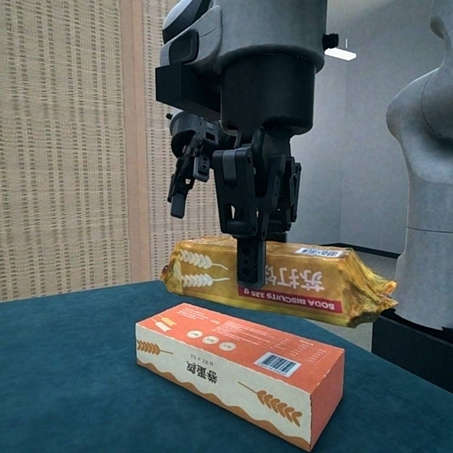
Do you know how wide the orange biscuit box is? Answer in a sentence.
The orange biscuit box has a width of 9.8 centimetres.

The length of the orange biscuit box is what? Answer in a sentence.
The physical length of the orange biscuit box comes to roughly 22.5 centimetres.

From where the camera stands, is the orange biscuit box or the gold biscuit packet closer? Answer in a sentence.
When the orange biscuit box and the gold biscuit packet are compared by distance to the camera, the closer is the gold biscuit packet.

